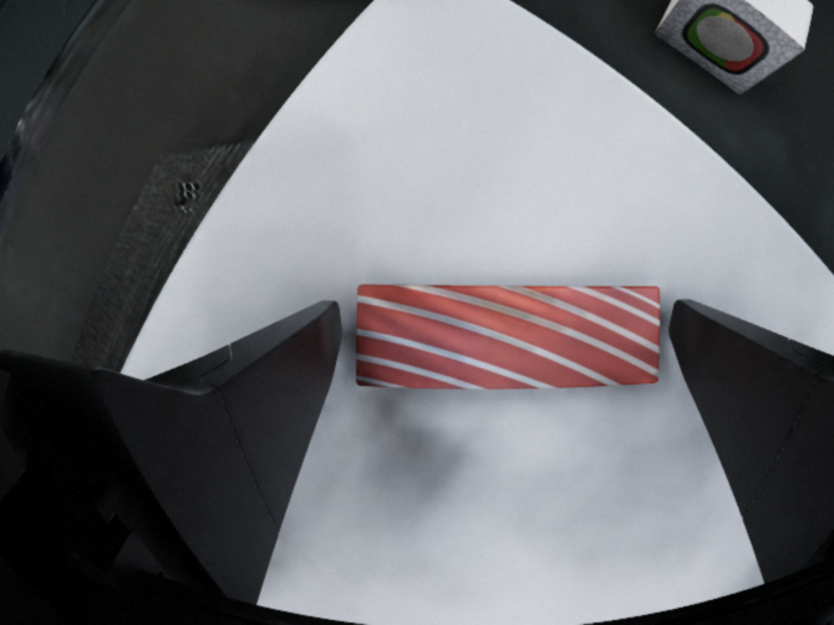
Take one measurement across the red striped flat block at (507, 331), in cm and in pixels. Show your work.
Actual span ≈ 2.4 cm
Endpoints: (507, 388), (508, 285)
Span in the image = √((508 - 507)² + (388 - 285)²) = 103 px
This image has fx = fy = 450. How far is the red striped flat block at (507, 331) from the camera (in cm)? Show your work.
Distance from the camera = focal length × actual span / span in the image = 450 × 2.4 / 103 = 10.5 cm
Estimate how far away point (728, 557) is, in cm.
11.0
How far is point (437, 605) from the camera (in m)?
0.112
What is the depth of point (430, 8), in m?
0.120
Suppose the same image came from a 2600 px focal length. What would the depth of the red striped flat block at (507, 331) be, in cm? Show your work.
Distance from the camera = focal length × actual span / span in the image = 2600 × 2.4 / 103 = 60.6 cm
